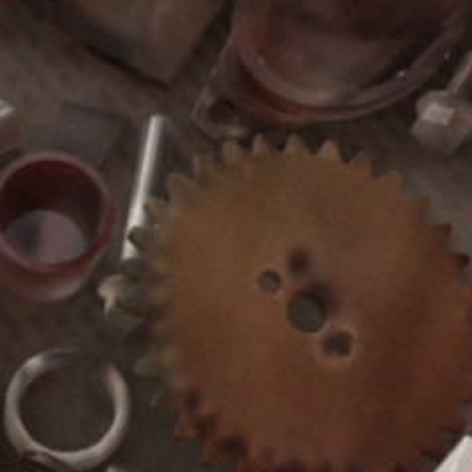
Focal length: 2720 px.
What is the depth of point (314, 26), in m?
0.530
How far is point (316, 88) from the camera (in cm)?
52.5
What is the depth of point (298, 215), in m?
0.509
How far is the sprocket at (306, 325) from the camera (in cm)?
49.5
